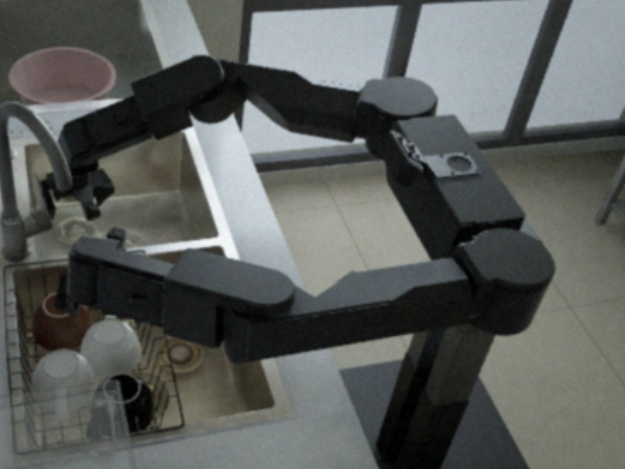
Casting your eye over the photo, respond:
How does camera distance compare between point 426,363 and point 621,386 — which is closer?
point 426,363

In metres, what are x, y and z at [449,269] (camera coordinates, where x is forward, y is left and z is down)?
(1.194, -0.191, 0.048)

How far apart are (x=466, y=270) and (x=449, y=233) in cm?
9.4

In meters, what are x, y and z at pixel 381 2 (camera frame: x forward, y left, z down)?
(2.672, -0.217, -0.730)

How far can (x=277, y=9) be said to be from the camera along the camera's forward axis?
2571mm

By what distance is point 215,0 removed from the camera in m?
2.473

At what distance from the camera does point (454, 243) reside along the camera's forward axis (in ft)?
4.145

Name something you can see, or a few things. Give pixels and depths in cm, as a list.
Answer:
- tap spout (11, 209): 143.2 cm

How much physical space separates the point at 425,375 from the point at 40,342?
0.788m

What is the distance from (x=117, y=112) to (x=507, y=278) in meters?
0.785

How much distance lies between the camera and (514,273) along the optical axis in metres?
1.181

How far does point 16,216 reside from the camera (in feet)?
4.756

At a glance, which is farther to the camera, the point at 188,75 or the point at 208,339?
the point at 188,75

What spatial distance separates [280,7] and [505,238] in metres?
1.553

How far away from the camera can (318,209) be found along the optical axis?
2.994m

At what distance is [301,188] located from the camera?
3.067 meters

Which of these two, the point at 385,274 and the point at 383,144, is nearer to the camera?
the point at 385,274

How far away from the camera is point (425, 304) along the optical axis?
1153 millimetres
